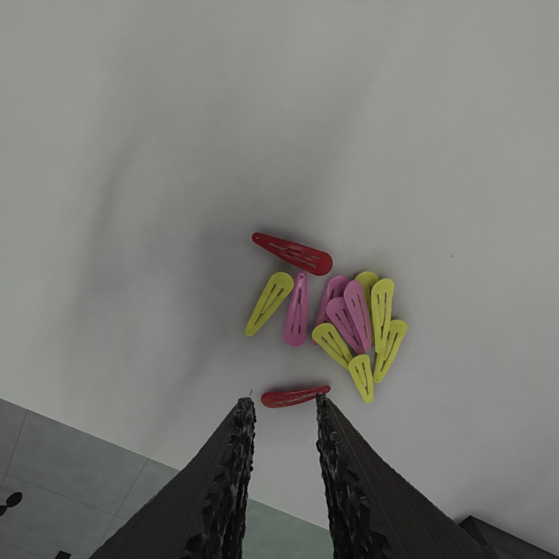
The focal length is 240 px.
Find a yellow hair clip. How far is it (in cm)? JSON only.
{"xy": [383, 289], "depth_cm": 12.2}
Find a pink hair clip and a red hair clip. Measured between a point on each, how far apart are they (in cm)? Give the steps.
Pink hair clip: at (301, 284), depth ≈ 12.7 cm
Red hair clip: at (327, 259), depth ≈ 12.4 cm
Gap in the image plane ≈ 1.9 cm
Depth gap = 12.7 - 12.4 = 0.3 cm
Straight-line distance = √(gap in the image plane² + depth gap²) = √(1.9² + 0.3²) = 1.9 cm
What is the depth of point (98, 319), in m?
0.140
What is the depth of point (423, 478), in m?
0.172
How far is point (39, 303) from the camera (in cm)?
13.8
